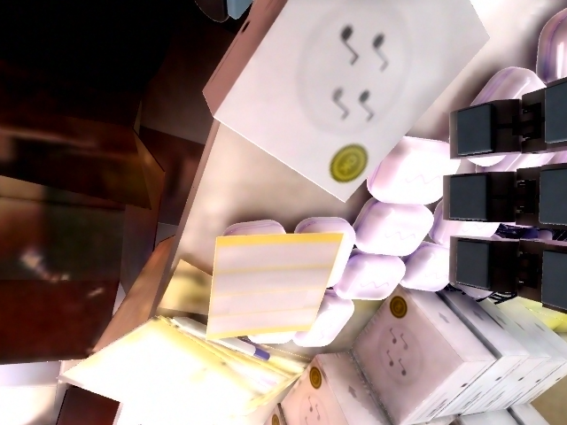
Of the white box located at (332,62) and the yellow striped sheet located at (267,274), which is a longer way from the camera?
the yellow striped sheet
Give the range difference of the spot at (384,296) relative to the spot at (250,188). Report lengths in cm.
approximately 7.7 cm
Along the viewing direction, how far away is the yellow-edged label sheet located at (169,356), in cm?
approximately 26.1 cm
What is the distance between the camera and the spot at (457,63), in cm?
approximately 14.8 cm
